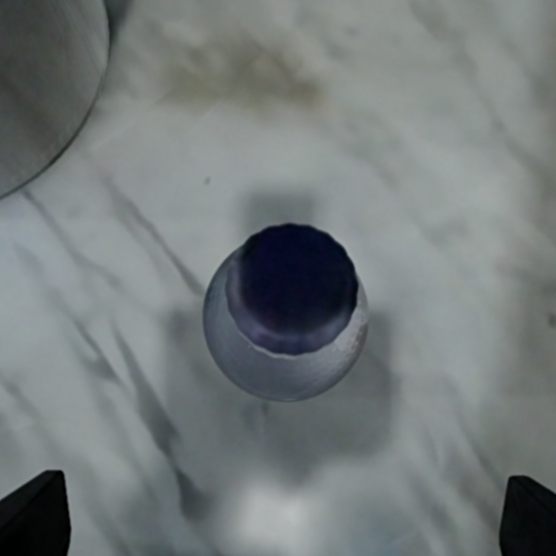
From the lens, the spot at (x=533, y=4) is about 0.419 meters away.
The range from the camera to the spot at (x=323, y=0) is 0.418 meters.
Relative to the camera, the spot at (x=157, y=305) sits at a depth of 0.385 meters.
The spot at (x=54, y=396) sits 0.376 meters from the camera.
The estimated depth of the spot at (x=310, y=480) from the camera is 0.371 meters.
Along the camera's viewing axis, the spot at (x=217, y=3) is 0.417 meters out.
From the viewpoint of this photo, the spot at (x=478, y=1) is 0.419 meters away.
The distance of the spot at (x=310, y=480) from the spot at (x=217, y=3) is about 0.295 meters.
